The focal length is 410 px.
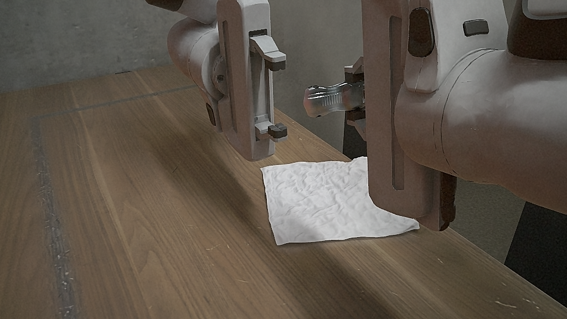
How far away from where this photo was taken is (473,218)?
6.330 ft

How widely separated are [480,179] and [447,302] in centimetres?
24.5

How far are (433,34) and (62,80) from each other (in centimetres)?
110.4

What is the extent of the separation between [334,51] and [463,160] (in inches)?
51.76

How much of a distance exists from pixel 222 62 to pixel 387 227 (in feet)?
1.00

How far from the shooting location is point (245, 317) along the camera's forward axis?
0.43m

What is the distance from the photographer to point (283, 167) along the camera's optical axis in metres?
0.69

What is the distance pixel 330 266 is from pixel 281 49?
1.03 meters

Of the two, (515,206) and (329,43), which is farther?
(515,206)

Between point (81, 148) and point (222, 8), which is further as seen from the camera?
point (81, 148)

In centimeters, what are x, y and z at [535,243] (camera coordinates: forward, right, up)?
(70.8, 44.0, -14.7)

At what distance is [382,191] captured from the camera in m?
0.37

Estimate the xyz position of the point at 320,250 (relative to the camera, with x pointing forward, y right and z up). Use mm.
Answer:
(521, 48, -117)

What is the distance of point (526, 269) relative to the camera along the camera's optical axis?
738 millimetres

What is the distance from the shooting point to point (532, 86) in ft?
0.67

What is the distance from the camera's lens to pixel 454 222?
190.7 cm

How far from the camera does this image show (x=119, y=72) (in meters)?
1.17

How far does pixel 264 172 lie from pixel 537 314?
0.41 meters

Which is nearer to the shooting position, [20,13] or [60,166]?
[60,166]

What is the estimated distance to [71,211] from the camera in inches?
23.72

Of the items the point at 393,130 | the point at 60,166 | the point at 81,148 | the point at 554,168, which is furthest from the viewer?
the point at 81,148

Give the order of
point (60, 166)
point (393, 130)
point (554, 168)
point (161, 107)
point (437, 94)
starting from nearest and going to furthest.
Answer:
point (554, 168) → point (437, 94) → point (393, 130) → point (60, 166) → point (161, 107)

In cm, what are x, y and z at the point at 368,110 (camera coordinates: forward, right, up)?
(36.3, 7.6, 4.4)
